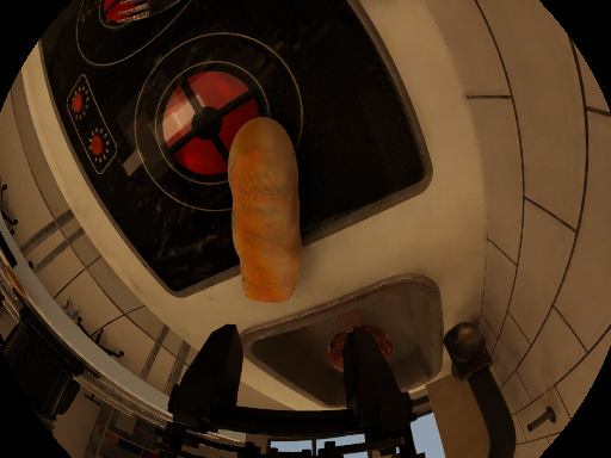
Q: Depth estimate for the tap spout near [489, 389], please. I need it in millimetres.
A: It's about 107 millimetres away.
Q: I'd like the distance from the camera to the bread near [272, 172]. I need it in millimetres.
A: 80 millimetres.
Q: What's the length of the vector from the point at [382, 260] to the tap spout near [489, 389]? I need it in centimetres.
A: Estimated: 15.7 centimetres.
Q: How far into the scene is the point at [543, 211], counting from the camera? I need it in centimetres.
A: Close to 6.2 centimetres.
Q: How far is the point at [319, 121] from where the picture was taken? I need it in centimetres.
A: 9.2 centimetres, roughly.
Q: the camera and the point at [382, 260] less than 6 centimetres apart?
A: Nope
